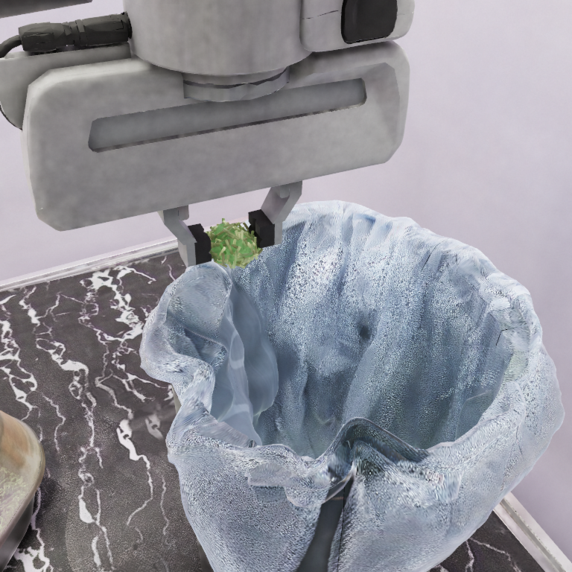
Input: Depth of the point at (558, 56) from the viewer? Use a full sentence.
Output: The camera is separated from the point at (558, 56) by 47.5 cm.
Input: How far is the point at (33, 499) from me, looking through this camera? Use a full sentence.
Output: The point at (33, 499) is at a depth of 54.1 cm.
Input: Depth reading at the point at (359, 371)? Use a full sentence.
Output: The range from the camera to the point at (359, 371) is 49.9 cm.
